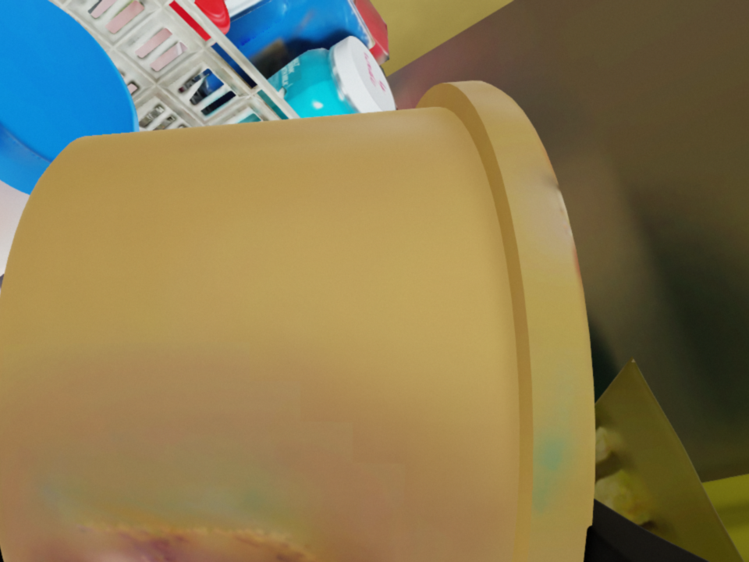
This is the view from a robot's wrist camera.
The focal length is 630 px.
how much to move the arm left or right and up or down so it lines up with the spot at [50, 151]
Options: right 2.9 inches and up 1.1 inches | left 2.9 inches and up 1.1 inches | left 2.9 inches and down 1.1 inches | right 2.9 inches and down 1.1 inches
Answer:
left 2.9 inches and up 1.1 inches
Tell the distance of the fingers tips to the spot at [185, 177].
Options: 2.1 inches | 1.0 inches
Answer:
2.1 inches
remaining gripper advance to the spot at [50, 151]?
Options: 3.1 inches | 4.9 inches
Answer:
4.9 inches
